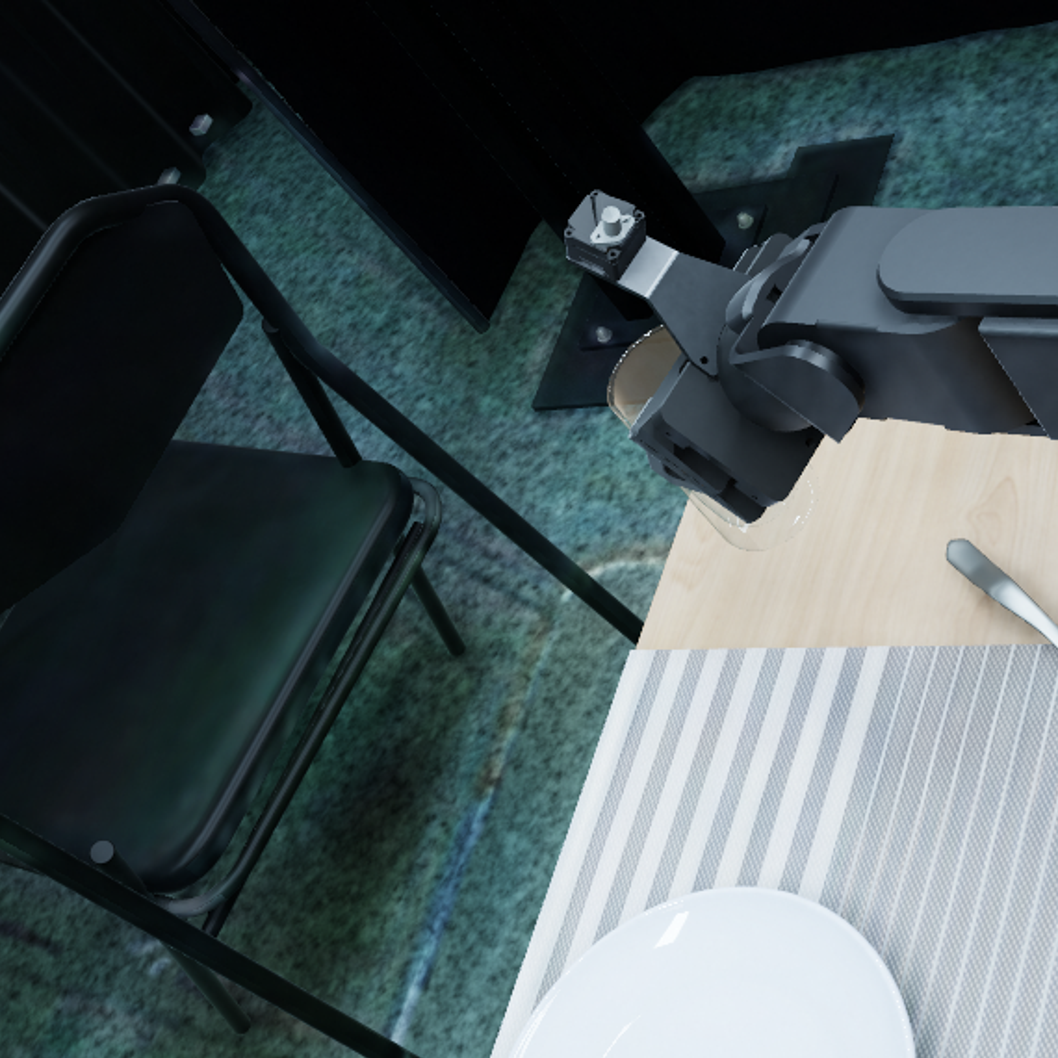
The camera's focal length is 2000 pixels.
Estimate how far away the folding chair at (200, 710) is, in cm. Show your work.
True span ≈ 47.2 cm
Endpoints: (78, 894), (400, 412)
Span in the image = √((400 - 78)² + (894 - 412)²) = 580 px
Depth = focal length × true span / span in the image = 2000 × 47.2 / 580 = 162.8 cm
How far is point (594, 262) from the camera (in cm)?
81.7
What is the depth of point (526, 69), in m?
2.061
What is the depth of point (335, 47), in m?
2.325
